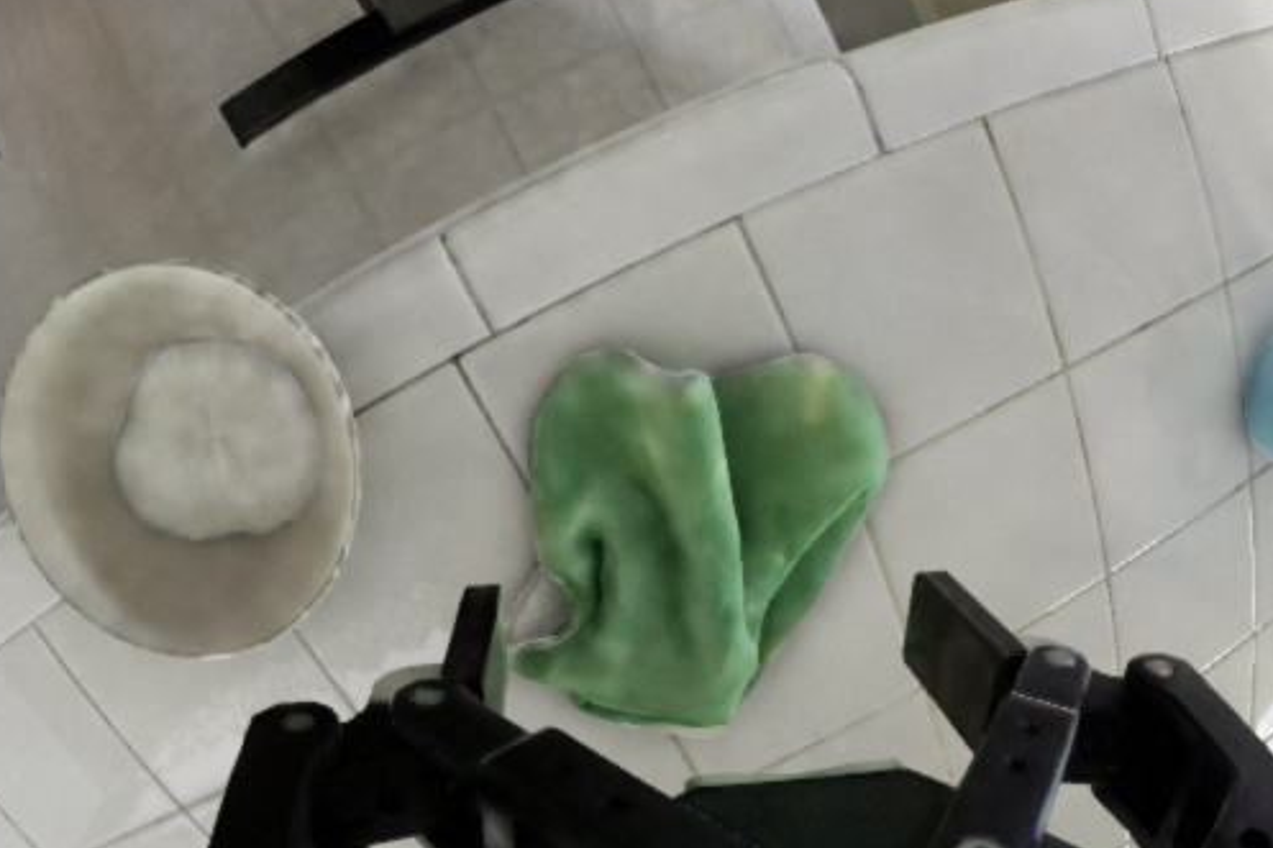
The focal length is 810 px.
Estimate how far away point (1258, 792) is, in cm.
8.2
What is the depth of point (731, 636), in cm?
28.1
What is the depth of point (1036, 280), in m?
0.289
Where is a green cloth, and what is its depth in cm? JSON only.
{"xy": [687, 518], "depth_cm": 26.7}
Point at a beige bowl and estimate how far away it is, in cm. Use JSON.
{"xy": [154, 464], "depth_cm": 25.4}
